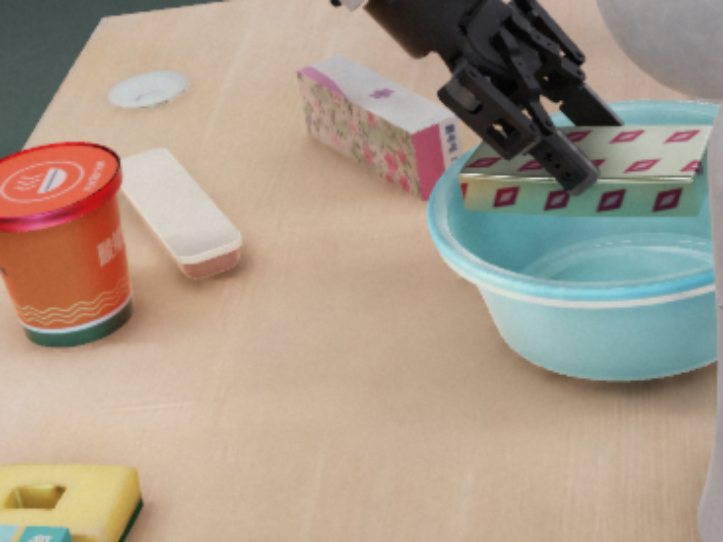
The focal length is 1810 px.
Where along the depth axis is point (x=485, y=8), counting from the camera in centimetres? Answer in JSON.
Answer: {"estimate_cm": 109.3}
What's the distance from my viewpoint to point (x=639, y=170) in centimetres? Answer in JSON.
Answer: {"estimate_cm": 107.3}
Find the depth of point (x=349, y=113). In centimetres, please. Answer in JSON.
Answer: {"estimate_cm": 140.3}
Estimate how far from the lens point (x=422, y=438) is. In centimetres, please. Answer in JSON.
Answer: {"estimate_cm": 109.2}
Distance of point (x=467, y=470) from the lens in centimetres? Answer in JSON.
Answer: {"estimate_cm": 105.8}
